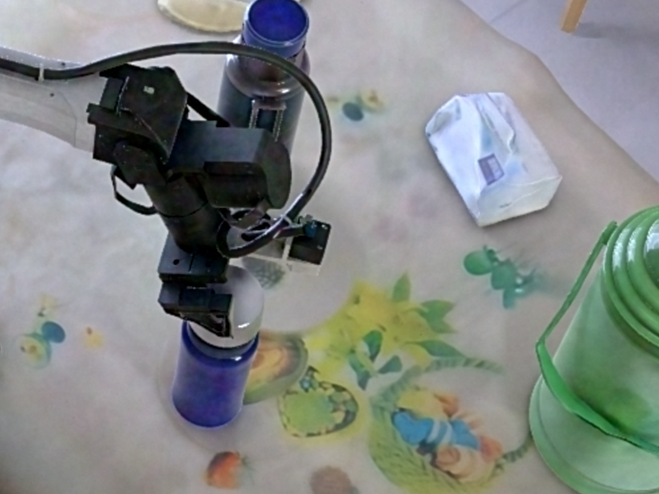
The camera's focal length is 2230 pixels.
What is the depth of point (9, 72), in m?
1.882
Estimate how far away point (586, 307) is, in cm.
204.6
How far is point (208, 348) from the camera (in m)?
2.087
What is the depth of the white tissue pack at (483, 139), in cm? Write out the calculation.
Actual size ~ 14.3 cm
Endpoints: (456, 95), (527, 212)
Apparent size = sqrt((527 - 456)**2 + (212 - 95)**2) = 137 px
Depth = focal length * actual size / apparent size = 2230 * 14.3 / 137 = 232.8 cm
